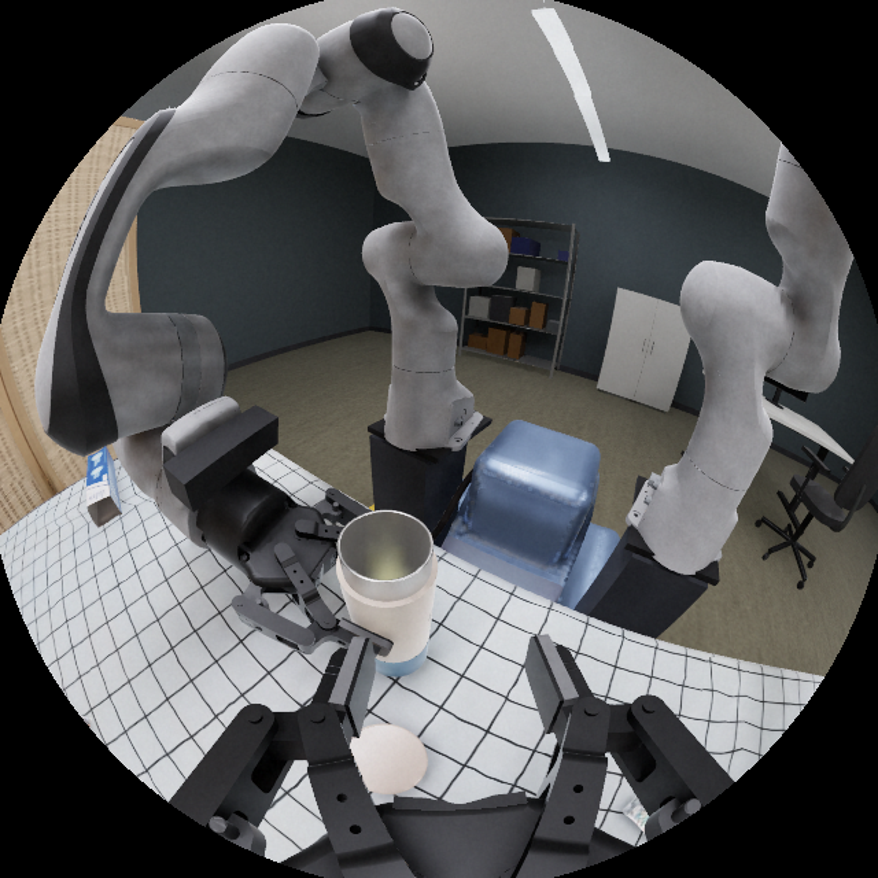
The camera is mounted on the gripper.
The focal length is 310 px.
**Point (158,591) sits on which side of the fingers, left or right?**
Left

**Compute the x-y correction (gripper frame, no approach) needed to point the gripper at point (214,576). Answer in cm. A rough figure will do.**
27cm to the left; 10cm down

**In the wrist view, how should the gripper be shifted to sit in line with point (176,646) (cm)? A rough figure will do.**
28cm to the left; 14cm down

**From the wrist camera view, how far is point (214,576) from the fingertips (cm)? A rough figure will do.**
Around 34cm

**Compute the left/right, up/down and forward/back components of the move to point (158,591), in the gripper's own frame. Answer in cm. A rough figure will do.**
35cm to the left; 11cm down; 12cm forward

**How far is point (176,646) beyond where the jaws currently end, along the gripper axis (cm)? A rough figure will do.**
Around 7cm

